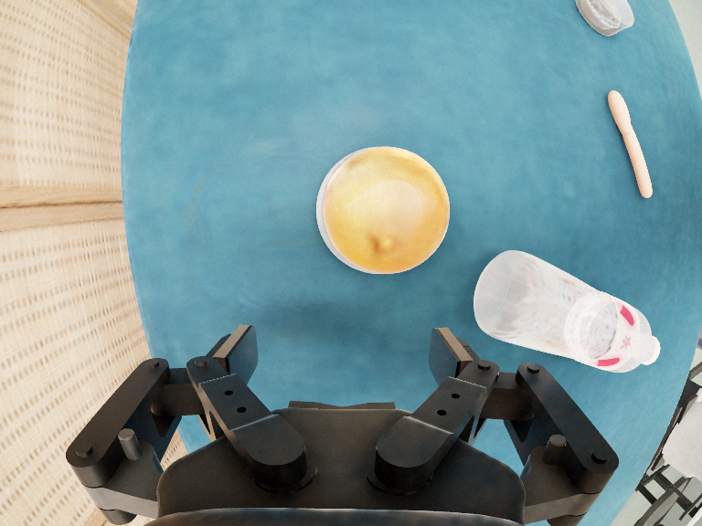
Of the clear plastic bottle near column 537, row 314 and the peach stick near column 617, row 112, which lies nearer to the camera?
The clear plastic bottle.
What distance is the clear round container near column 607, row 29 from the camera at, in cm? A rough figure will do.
Roughly 17 centimeters.
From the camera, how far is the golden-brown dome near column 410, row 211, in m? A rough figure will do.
Roughly 0.16 meters.
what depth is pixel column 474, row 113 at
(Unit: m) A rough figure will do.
Roughly 0.20 meters.
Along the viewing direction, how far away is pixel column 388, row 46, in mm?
Roughly 186 millimeters.
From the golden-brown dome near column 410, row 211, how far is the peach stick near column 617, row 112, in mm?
Roughly 244 millimeters.
